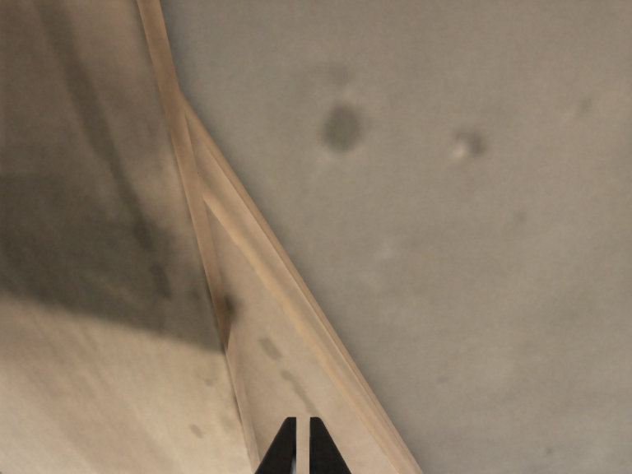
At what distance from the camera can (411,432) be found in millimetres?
185

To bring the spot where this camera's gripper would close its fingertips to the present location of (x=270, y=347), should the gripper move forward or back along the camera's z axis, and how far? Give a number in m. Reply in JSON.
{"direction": "forward", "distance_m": 0.031}

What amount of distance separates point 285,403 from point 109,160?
0.125m

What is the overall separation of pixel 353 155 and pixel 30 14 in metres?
0.078

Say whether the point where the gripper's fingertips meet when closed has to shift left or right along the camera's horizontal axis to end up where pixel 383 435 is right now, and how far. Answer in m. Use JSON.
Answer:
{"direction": "right", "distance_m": 0.038}

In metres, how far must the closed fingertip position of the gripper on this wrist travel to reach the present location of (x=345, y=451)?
0.091

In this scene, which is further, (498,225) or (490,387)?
(490,387)

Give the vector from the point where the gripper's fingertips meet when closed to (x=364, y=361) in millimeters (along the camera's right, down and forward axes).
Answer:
(26, -4, 50)

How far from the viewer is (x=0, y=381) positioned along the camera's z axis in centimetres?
13.7

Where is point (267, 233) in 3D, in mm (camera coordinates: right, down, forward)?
(-16, -1, 112)

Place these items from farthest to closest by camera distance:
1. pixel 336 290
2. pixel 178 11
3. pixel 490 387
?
pixel 490 387, pixel 336 290, pixel 178 11

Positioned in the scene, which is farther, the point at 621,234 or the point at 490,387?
the point at 490,387

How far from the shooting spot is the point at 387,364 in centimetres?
15.4

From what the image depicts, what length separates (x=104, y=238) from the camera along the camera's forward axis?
0.096 m

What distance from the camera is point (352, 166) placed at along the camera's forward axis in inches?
4.08

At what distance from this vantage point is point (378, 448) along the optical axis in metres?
0.175

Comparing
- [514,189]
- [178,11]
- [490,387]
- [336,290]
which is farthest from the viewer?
[490,387]

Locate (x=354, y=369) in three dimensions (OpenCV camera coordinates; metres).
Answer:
(0.017, 0.058, 0.150)

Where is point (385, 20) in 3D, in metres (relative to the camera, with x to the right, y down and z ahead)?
(0.017, -0.052, 0.083)

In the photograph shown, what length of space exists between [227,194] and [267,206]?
15 millimetres

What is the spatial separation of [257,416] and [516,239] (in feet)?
0.446

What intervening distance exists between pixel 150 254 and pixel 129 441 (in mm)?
116

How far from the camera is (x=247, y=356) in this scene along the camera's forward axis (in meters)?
0.138

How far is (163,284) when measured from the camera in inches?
4.12

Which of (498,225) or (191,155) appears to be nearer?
(191,155)

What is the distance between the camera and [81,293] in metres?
0.108
